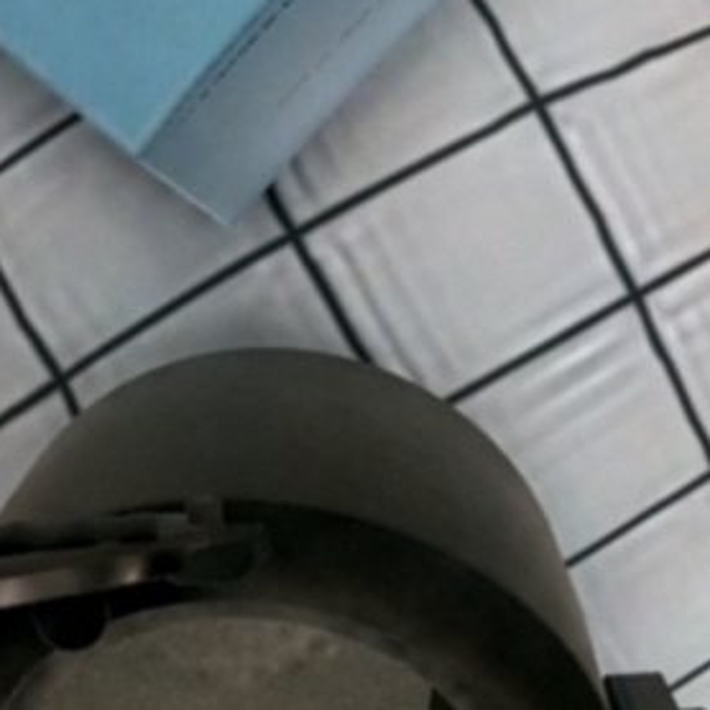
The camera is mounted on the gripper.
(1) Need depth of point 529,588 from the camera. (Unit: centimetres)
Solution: Approximately 7 cm.
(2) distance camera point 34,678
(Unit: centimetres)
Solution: Looks like 7 cm.
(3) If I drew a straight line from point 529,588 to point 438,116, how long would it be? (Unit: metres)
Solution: Roughly 0.09 m in a straight line.
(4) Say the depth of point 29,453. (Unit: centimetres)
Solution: Roughly 14 cm from the viewpoint.
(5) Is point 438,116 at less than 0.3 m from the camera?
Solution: yes
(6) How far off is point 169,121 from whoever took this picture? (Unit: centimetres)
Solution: About 7 cm.
